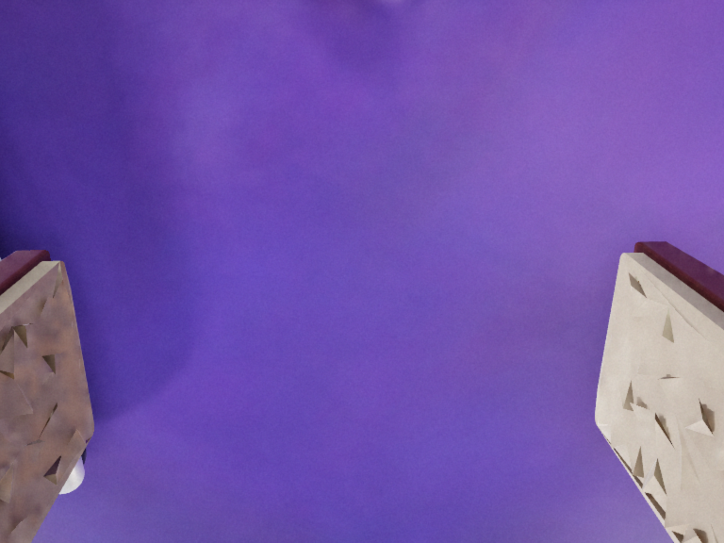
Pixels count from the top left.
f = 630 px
Prompt: Depth of point [702, 275] from the viewer in metres? Digits only.
Response: 0.061

Prompt: Depth of point [83, 406] from the viewer in metres? Digits only.
Response: 0.071

Prompt: Depth of point [629, 452] from the viewer in metres? Digits only.
Response: 0.068

Prompt: Depth of point [24, 519] from the viewer in metres? Digits only.
Response: 0.056

Prompt: Depth of point [64, 436] from the viewer in metres? Digits only.
Response: 0.066

